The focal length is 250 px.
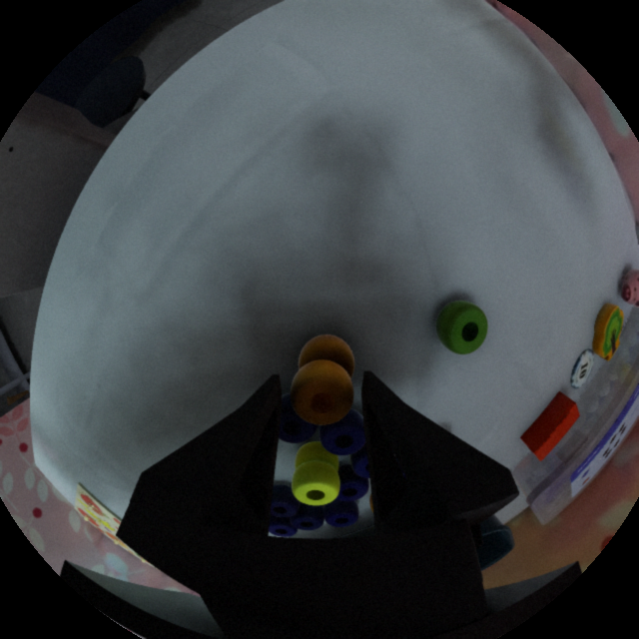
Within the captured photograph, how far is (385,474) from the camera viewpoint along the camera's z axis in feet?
0.26

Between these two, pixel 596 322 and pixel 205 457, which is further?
pixel 596 322

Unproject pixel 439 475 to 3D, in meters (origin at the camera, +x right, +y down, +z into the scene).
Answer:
(0.024, 0.031, 0.040)

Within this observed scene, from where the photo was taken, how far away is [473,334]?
117 mm

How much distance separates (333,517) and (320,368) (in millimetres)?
140

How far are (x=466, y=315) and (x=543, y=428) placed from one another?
15.3 centimetres

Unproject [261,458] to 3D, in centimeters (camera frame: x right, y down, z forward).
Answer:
(-2.3, 5.5, 8.8)

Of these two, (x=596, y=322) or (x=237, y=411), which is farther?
(x=596, y=322)

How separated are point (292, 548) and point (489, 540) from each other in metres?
0.32

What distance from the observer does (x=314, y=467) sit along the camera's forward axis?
12.5cm

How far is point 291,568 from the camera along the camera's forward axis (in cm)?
2.7

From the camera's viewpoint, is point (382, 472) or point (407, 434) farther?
point (382, 472)

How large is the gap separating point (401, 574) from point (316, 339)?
10.5cm

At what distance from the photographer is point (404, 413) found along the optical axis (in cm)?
6.7

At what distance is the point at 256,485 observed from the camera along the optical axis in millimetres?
80

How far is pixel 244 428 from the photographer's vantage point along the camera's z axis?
0.06 meters

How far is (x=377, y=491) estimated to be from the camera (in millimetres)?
77
